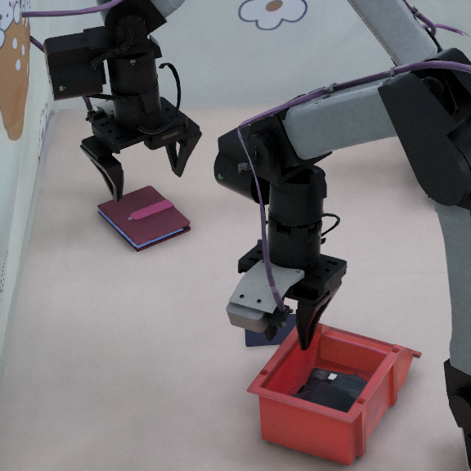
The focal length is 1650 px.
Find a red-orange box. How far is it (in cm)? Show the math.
Pixel: (351, 428)
Endpoints: (261, 370), (386, 409)
Apparent size = sqrt((386 - 261)^2 + (409 - 370)^2) = 131 px
Real size: about 15.0 cm
Depth = focal length * real size / apparent size = 1650 * 15.0 / 131 = 188.9 cm
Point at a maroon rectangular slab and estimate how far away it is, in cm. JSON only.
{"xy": [136, 224], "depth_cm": 209.8}
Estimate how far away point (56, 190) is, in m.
2.180
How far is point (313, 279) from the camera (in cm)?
173.5
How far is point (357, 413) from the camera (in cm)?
172.7
